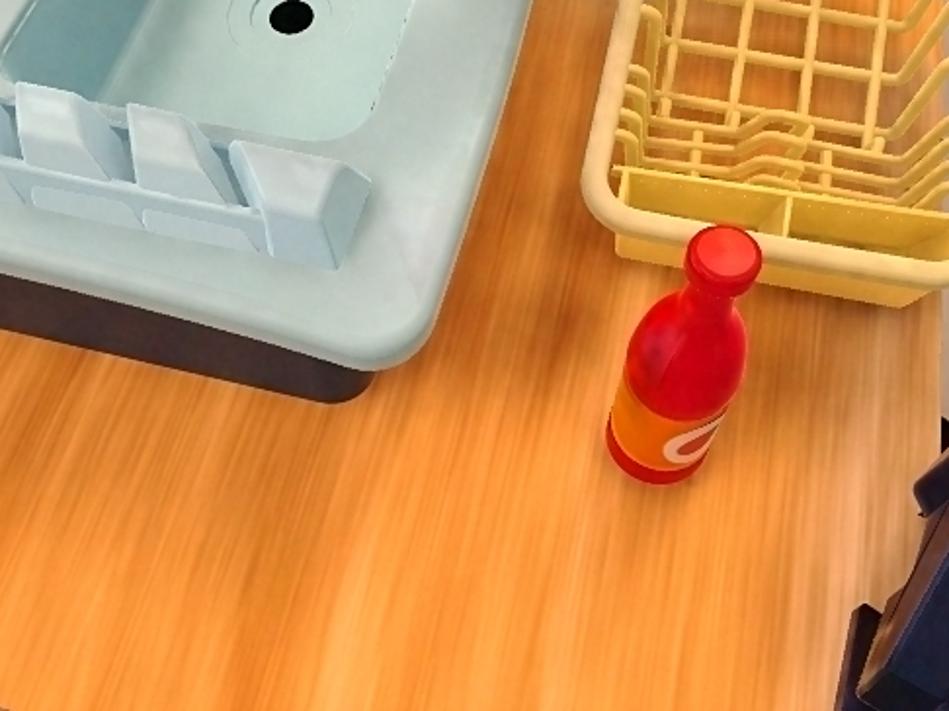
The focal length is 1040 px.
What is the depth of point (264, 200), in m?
0.26
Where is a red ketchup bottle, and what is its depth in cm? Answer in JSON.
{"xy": [659, 372], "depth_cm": 28.1}
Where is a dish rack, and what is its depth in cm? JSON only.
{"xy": [813, 229], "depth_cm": 36.8}
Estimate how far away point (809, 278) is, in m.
0.36
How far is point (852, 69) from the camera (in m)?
0.41
